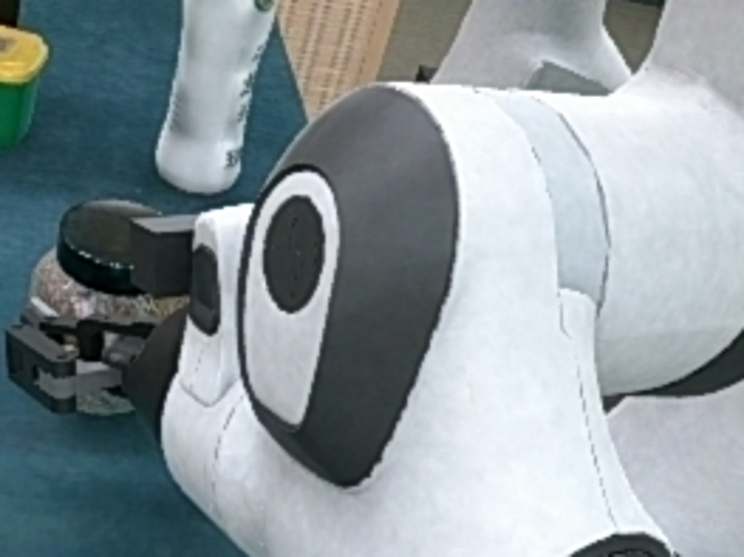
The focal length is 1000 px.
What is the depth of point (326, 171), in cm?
26.0
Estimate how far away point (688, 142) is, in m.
0.291
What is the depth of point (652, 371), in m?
0.299
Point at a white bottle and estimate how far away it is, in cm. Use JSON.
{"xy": [207, 134], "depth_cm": 72.4}
